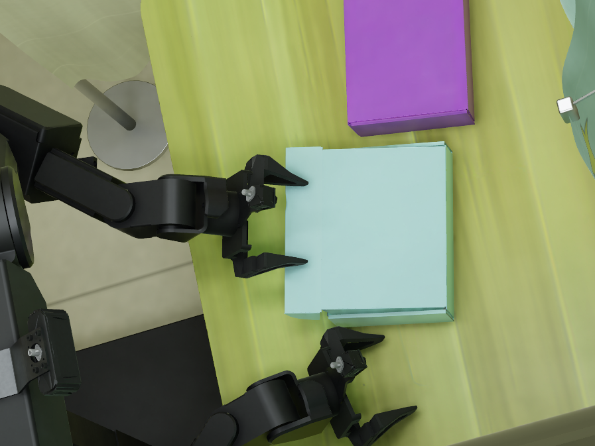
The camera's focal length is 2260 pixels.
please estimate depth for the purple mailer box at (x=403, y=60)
2.9 m
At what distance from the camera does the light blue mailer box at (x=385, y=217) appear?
2.9 m
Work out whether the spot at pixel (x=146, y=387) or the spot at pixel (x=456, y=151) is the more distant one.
The spot at pixel (x=146, y=387)
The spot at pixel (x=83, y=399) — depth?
3.5 m
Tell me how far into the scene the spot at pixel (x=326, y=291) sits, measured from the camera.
2.8 m
